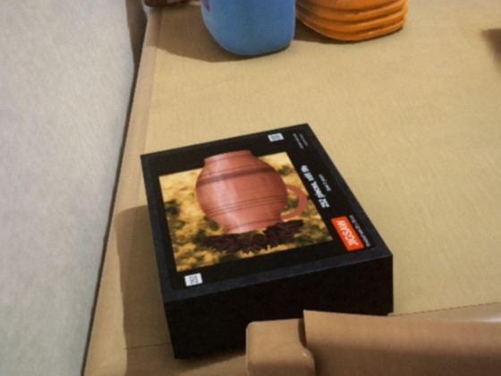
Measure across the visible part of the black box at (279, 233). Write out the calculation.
Real size ≈ 14.4 cm
Opposite edges: (155, 258), (367, 216)
Apparent size = √((367 − 155)² + (258 − 216)²) = 216 px
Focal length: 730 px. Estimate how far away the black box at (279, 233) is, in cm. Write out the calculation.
Depth = focal length × real size ÷ apparent size = 730 × 14.4 ÷ 216 = 48.7 cm
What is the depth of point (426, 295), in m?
0.491
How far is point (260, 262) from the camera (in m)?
0.461
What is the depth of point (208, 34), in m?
1.002
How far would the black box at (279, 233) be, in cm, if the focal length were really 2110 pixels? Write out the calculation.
Depth = focal length × real size ÷ apparent size = 2110 × 14.4 ÷ 216 = 140.7 cm
